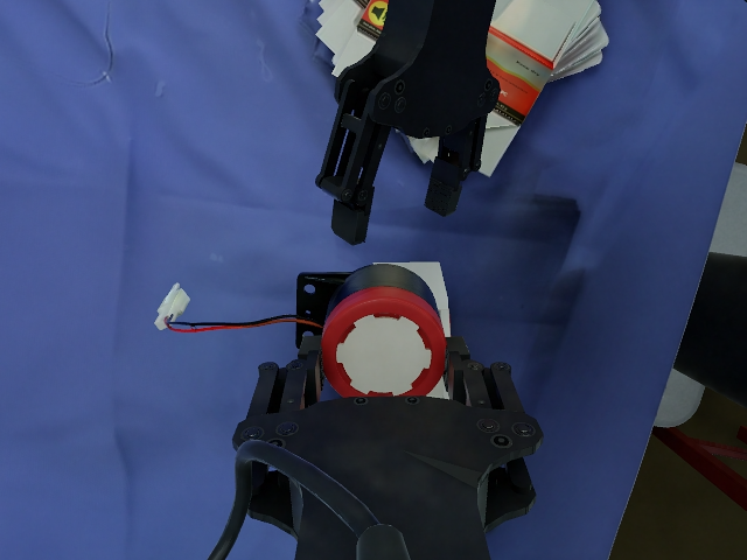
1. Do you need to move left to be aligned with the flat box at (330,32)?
yes
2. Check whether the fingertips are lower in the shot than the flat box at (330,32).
yes
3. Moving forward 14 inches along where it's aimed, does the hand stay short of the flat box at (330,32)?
no
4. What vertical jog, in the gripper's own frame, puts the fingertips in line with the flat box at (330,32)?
up: 5.6 inches
